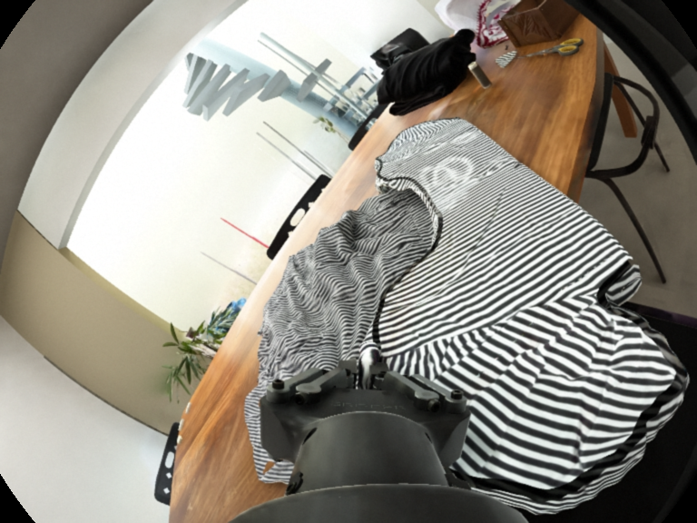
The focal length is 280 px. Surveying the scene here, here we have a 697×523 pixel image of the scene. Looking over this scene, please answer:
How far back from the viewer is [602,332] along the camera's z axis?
0.104 meters

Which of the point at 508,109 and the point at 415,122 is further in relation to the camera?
the point at 415,122

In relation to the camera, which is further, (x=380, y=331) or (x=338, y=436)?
(x=380, y=331)

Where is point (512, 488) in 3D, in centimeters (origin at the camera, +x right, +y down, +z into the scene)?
(8.6, 12.0, 9.5)

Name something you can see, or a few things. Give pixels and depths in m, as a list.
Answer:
- black garment (444,58): 0.526 m
- black seat (607,86): 0.486 m

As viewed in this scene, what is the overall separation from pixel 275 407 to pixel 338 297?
30.2 cm

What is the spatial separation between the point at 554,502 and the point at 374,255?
1.249ft

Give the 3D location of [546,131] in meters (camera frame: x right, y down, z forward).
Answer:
(0.257, -0.168, 0.273)

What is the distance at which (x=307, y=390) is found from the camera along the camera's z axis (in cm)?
10.9

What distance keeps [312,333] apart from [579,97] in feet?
1.690

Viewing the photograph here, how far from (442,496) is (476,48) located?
40.73 inches

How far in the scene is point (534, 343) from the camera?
0.427ft

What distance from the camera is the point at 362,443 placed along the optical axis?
6.2 centimetres

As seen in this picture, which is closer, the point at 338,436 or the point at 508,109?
the point at 338,436

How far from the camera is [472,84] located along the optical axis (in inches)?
20.41

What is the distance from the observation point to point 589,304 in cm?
11.9

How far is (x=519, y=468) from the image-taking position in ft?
0.293

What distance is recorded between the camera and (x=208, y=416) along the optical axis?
0.642m
